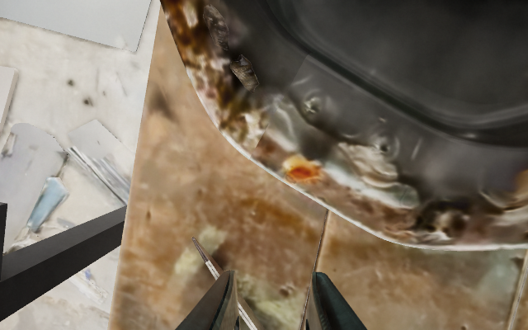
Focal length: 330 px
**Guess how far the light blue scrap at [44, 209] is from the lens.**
About 44.8 in.

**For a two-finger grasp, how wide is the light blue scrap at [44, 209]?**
About 2.5 in.

